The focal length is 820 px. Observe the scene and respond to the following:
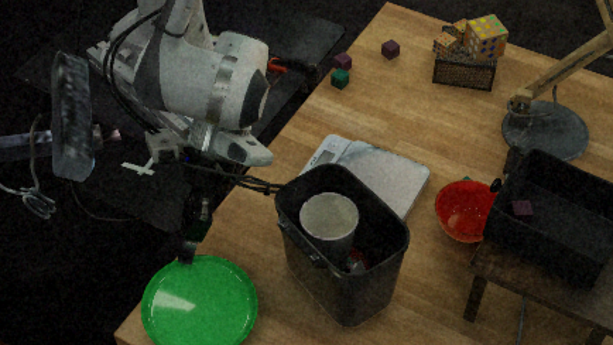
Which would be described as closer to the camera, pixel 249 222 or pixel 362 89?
pixel 249 222

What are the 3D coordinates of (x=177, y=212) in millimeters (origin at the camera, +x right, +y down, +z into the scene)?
(-216, 67, 1374)

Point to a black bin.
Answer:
[370,287]

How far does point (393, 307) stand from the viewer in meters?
1.254

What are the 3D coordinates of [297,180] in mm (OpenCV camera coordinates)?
(-13, 11, 1203)

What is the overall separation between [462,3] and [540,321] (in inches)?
71.74

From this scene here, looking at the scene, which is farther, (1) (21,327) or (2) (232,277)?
(1) (21,327)

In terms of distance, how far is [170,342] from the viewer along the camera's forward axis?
1.201 meters

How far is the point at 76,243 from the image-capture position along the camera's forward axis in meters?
2.221

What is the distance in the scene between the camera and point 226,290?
1255 millimetres

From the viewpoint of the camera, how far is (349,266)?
1265 mm

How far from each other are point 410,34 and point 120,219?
2.250 ft

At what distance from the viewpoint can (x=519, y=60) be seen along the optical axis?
160.9cm

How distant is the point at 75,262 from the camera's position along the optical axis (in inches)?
85.90

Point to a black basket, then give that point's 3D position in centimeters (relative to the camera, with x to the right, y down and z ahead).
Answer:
[558,200], at (35.9, 4.0, 118.7)

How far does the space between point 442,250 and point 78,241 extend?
1.237 meters

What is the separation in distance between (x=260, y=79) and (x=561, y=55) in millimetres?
1810

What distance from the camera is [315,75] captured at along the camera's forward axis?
1.552 meters

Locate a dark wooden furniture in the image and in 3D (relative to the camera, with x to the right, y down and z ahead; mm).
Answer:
(531, 277), at (302, 141, 1113)

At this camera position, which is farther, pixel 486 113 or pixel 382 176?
pixel 486 113

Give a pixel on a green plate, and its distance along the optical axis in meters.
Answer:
(197, 328), 1.214 meters

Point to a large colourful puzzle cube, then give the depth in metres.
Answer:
(493, 41), 1.489 metres
